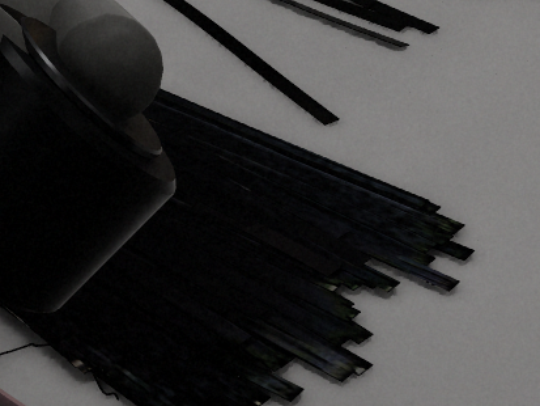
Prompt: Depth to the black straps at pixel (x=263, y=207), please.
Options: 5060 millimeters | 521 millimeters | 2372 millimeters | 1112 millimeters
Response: 1112 millimeters

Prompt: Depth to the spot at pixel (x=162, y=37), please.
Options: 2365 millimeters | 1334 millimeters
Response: 1334 millimeters

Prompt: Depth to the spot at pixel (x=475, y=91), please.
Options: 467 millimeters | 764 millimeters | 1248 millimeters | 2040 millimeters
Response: 1248 millimeters

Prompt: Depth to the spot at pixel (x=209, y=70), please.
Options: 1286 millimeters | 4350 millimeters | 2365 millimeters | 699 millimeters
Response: 1286 millimeters

